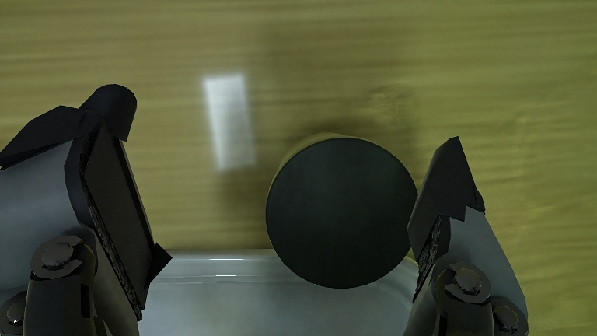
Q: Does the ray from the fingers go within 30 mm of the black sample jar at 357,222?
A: no
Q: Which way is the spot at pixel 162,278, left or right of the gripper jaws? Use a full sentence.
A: For alignment with the spot at pixel 162,278, the direction of travel is left.
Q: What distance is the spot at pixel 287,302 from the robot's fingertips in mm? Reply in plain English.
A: Distance from the fingertips to the spot at pixel 287,302: 139 mm.
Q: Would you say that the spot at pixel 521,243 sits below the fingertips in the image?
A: Yes.
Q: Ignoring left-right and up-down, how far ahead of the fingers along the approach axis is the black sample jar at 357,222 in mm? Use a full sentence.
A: The along-axis distance from the fingertips to the black sample jar at 357,222 works out to 8 mm.
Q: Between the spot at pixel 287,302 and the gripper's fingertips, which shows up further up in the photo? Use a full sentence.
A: The gripper's fingertips are further up in the photo.
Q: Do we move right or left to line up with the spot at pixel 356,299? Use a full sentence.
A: To line up with the spot at pixel 356,299, the gripper must shift right.
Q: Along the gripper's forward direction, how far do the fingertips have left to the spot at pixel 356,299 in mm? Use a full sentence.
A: The approach-axis offset between the TCP and the spot at pixel 356,299 is 18 mm.
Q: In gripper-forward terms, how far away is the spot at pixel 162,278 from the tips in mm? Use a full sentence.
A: The along-axis distance from the fingertips to the spot at pixel 162,278 works out to 25 mm.
